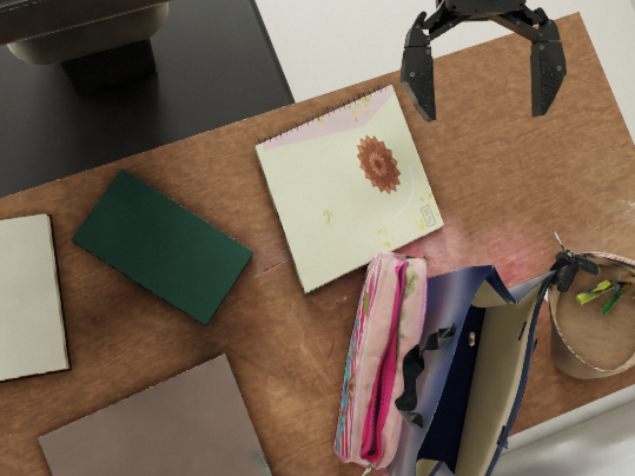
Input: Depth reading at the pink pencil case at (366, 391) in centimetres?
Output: Around 102.1 centimetres.
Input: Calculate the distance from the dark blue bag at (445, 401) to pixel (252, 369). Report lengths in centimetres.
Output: Around 24.6 centimetres.
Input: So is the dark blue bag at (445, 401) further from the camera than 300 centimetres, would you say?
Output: No.
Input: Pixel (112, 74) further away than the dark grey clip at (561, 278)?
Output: Yes.
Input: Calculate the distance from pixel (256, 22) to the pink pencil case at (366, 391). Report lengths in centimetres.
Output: Just about 86.3 centimetres.
